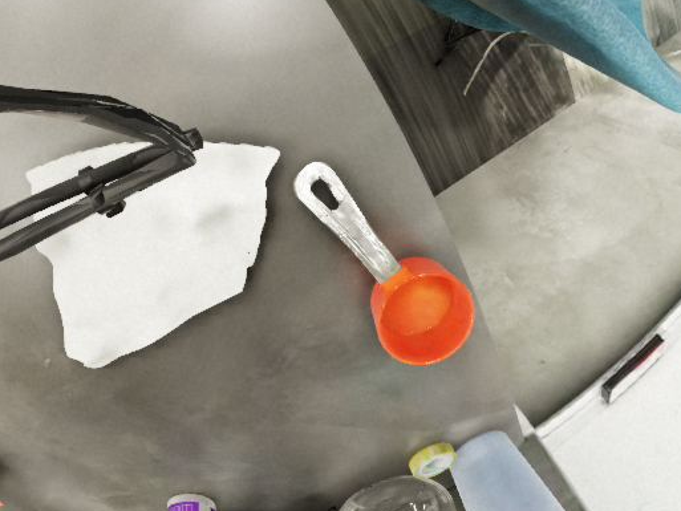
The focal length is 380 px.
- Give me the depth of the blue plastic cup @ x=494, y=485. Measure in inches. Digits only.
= 11.5
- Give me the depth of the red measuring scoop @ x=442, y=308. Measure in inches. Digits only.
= 8.9
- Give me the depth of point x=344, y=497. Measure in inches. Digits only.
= 13.6
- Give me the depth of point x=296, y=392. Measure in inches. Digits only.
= 9.8
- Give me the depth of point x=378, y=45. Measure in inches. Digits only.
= 37.2
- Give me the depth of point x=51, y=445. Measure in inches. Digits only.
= 8.7
